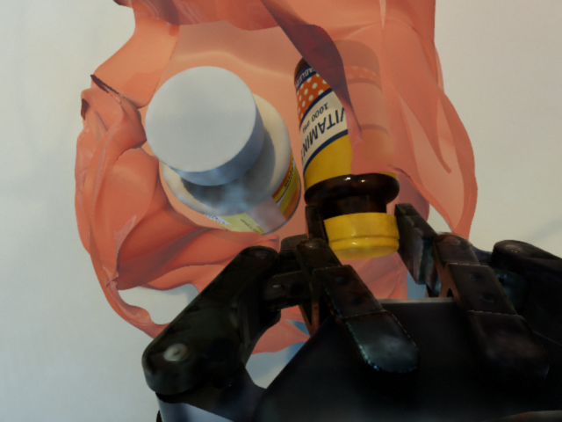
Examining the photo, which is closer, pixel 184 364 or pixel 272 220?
pixel 184 364

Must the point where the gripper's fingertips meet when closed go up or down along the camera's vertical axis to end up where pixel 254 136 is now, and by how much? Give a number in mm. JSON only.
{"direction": "up", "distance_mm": 31}

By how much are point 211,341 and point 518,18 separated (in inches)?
11.07

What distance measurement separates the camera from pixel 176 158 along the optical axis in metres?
0.116

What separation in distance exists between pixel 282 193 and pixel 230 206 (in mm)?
28

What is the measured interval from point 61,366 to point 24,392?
2.4cm

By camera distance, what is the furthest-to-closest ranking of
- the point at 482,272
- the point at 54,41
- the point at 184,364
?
the point at 54,41 > the point at 482,272 > the point at 184,364

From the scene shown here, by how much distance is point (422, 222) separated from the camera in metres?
0.145

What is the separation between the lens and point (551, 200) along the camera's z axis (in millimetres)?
211

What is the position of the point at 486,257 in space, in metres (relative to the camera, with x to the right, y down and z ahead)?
(0.074, 0.016, 0.125)

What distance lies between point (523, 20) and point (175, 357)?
11.43 inches

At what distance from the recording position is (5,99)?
9.11 inches

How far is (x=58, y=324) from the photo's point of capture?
0.669 ft

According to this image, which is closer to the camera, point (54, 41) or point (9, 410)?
point (9, 410)

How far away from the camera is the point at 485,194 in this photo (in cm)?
21.2

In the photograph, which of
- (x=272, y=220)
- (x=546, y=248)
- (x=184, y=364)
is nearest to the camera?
(x=184, y=364)

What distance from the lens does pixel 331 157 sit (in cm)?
16.2

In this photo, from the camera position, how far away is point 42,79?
0.766 ft

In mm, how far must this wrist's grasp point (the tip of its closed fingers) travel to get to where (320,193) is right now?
24

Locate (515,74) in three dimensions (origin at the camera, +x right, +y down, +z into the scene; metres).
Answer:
(0.152, -0.089, 0.227)

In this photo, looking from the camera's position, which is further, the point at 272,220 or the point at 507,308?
the point at 272,220

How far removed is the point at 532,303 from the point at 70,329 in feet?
0.742

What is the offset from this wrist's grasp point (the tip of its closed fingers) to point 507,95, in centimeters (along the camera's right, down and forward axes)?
(10.8, -8.0, 5.2)

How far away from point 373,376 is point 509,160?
0.202 metres

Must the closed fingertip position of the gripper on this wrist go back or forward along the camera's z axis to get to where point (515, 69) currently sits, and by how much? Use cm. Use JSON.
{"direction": "forward", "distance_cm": 5.5}

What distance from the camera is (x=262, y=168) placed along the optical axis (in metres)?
0.136

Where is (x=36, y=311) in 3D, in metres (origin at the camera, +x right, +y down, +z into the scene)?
(-0.144, 0.059, 0.205)
